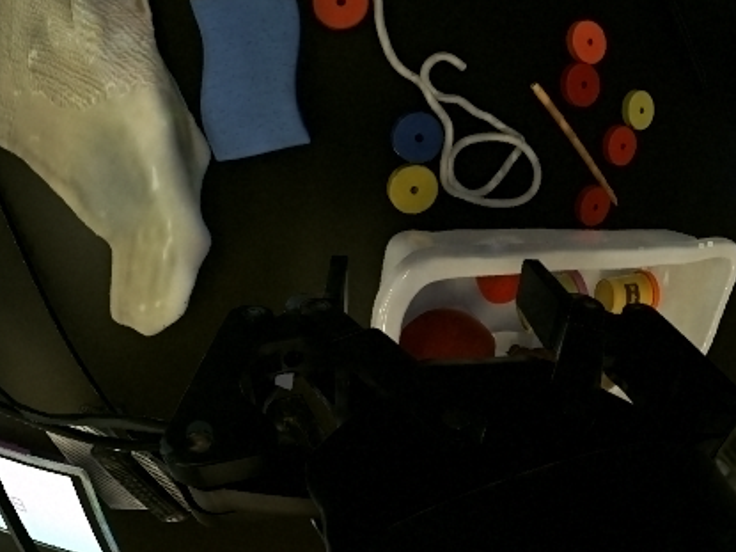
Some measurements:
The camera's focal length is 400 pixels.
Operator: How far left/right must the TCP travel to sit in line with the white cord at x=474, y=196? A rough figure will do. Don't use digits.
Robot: Five centimetres to the right
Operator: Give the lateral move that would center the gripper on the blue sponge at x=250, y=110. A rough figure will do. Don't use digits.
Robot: Ten centimetres to the left
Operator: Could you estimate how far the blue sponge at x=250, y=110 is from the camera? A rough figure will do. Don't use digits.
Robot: Twenty-four centimetres
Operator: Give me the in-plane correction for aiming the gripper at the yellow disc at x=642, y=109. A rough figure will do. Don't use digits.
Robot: Twenty-two centimetres to the right, then eight centimetres up
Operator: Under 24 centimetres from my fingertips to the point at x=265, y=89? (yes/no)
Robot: Yes
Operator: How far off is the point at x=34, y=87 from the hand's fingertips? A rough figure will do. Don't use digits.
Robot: Twenty-eight centimetres
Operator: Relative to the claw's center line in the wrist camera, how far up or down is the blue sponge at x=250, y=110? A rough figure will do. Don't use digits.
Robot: Six centimetres up
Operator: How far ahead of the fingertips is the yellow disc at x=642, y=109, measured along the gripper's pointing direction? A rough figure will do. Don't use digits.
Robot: Sixteen centimetres
